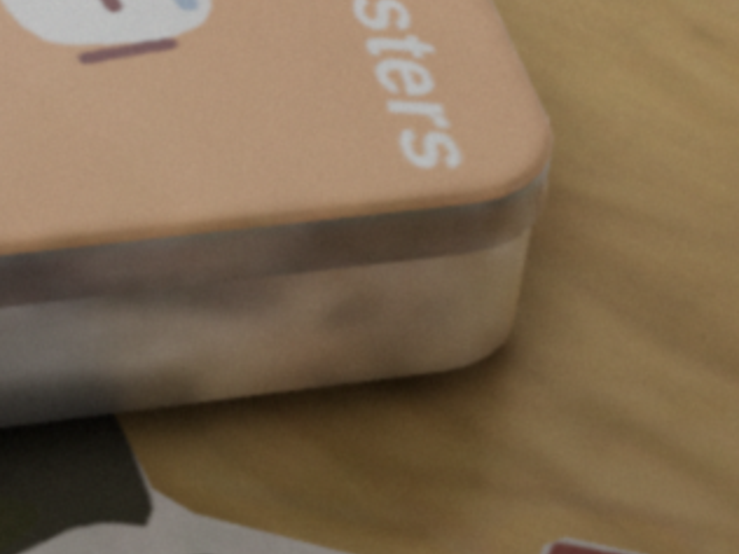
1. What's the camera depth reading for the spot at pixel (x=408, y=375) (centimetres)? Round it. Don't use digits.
twenty-two centimetres
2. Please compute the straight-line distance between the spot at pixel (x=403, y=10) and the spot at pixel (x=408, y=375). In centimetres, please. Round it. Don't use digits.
three centimetres
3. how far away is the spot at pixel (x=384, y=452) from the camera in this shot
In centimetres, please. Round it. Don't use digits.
twenty-two centimetres
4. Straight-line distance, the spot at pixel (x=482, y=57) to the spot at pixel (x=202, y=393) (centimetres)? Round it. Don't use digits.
four centimetres
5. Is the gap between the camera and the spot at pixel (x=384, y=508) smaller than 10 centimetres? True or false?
false
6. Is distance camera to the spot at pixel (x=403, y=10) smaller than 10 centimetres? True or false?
false
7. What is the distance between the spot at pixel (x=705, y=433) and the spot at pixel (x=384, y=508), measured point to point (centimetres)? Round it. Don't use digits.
three centimetres
